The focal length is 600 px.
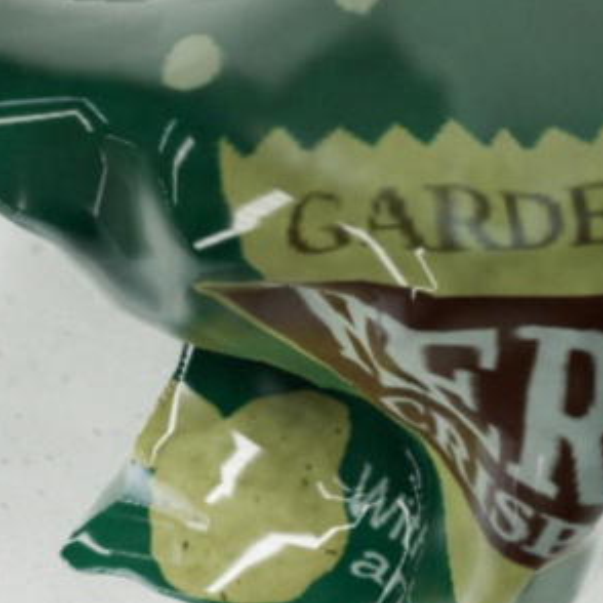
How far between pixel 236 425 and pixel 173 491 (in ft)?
0.057

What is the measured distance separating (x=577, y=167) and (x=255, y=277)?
2.8 centimetres

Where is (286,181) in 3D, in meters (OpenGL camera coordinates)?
(-0.001, 0.009, -0.045)

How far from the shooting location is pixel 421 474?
8.9cm

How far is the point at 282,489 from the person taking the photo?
0.322ft

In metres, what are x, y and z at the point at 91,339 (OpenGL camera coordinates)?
(-0.054, -0.009, -0.166)

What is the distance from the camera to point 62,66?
5.1 centimetres

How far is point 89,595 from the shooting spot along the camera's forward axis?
0.837 feet

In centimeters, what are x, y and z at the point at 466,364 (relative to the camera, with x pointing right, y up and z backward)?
(1.4, -0.5, -5.0)

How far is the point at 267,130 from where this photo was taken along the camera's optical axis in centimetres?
4.5

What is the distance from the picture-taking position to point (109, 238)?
0.060 meters

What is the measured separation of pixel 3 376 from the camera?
7.00 inches

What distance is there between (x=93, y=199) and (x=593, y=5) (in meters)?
0.049

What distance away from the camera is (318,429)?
0.098 metres

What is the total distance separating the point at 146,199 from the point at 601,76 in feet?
0.131

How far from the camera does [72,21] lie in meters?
0.056
